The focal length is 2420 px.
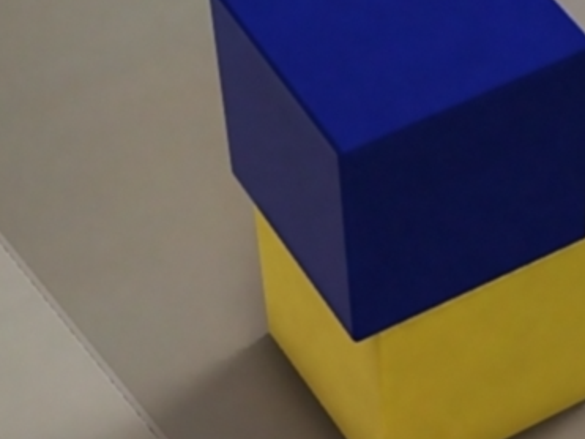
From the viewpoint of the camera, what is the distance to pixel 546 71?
1.610 feet

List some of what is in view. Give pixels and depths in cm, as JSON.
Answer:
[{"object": "yellow cube", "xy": [497, 329], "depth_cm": 54.3}, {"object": "blue cube", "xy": [481, 98], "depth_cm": 48.6}]

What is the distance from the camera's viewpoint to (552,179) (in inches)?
20.30

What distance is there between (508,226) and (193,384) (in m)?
0.11

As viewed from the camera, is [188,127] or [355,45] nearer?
[355,45]

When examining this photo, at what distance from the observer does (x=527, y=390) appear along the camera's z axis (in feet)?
1.86

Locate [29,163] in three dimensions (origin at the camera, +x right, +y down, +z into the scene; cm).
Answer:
(-7.0, -1.5, 64.8)

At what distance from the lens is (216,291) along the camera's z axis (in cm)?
61.4

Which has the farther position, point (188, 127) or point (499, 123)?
point (188, 127)

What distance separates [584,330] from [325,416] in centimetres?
6.8

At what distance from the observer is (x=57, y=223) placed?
0.63 m

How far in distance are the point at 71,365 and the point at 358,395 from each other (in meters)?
0.08

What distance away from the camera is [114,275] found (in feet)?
2.03

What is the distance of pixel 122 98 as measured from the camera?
66.2cm

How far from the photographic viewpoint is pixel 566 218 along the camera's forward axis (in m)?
0.53

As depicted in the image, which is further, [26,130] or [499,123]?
[26,130]

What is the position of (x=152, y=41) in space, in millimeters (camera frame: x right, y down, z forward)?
(-39, -50, 677)
